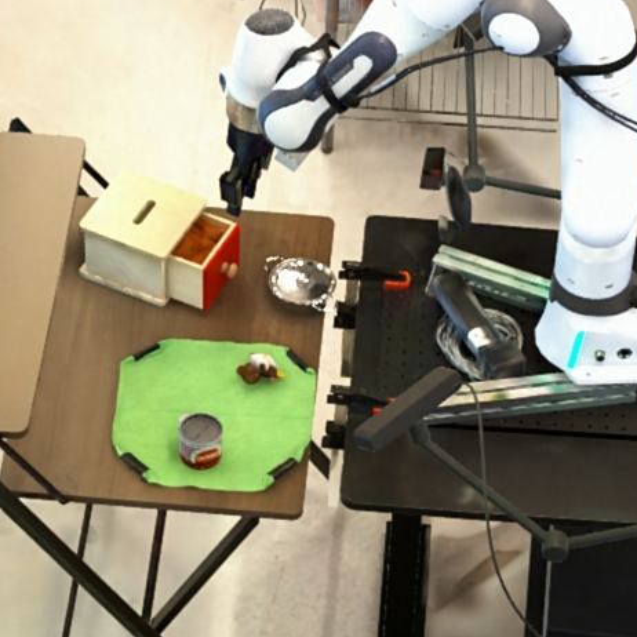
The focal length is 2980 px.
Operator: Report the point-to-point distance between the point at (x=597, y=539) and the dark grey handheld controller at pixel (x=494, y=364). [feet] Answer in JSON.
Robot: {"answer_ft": 1.2}
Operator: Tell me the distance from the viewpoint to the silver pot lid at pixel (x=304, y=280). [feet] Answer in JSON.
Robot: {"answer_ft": 15.1}
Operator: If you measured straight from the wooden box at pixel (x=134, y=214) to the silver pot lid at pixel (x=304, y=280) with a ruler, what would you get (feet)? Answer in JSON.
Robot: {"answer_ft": 0.9}
